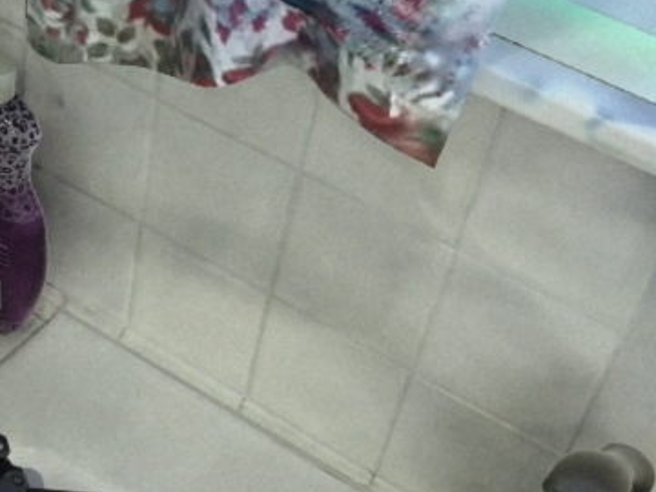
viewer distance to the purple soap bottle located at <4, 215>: 80.8cm
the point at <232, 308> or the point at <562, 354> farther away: the point at <232, 308>
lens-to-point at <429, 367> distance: 77.7cm
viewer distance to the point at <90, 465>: 82.9cm
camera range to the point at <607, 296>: 68.0cm
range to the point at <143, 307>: 89.0cm
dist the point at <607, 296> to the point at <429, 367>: 14.4cm
